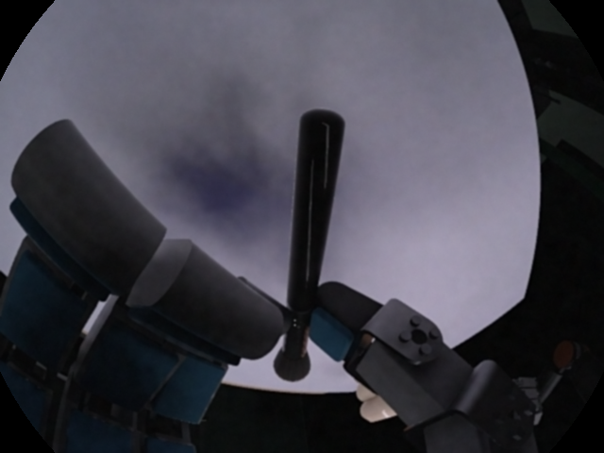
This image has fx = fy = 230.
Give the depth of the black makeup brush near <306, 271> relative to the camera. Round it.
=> ~7 centimeters
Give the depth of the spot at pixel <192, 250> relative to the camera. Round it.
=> ~3 centimeters
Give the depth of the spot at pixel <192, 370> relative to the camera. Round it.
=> ~7 centimeters
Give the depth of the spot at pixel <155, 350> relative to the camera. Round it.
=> ~5 centimeters
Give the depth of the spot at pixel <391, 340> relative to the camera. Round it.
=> ~6 centimeters
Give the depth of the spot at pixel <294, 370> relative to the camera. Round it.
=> ~11 centimeters
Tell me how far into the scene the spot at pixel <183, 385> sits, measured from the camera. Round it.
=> ~7 centimeters
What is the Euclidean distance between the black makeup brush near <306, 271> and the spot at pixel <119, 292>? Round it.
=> ~6 centimeters
